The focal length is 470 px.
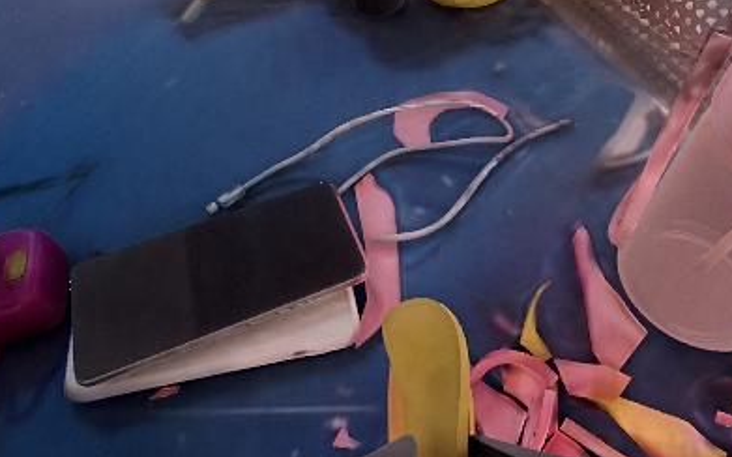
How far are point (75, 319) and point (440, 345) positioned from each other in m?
0.23

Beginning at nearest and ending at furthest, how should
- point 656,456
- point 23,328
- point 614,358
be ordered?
point 656,456 → point 614,358 → point 23,328

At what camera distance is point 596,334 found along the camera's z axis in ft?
0.83

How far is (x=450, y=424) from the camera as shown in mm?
92

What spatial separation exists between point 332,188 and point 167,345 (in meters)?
0.12

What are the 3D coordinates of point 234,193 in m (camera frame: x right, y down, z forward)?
(-0.087, -0.025, 0.320)

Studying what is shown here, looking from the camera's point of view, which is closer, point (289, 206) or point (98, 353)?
point (98, 353)

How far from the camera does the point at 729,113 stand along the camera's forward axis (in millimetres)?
166

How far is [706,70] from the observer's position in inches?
7.12

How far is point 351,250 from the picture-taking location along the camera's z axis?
0.890ft

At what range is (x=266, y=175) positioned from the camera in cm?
32.9

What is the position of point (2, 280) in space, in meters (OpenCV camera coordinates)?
(-0.192, 0.026, 0.265)

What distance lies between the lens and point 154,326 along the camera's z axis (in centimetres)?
25.5

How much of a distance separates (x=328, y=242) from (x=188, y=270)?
7.9cm

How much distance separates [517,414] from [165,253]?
0.21m

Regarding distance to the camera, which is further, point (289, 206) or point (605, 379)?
point (289, 206)

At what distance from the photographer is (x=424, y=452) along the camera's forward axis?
4.14 inches
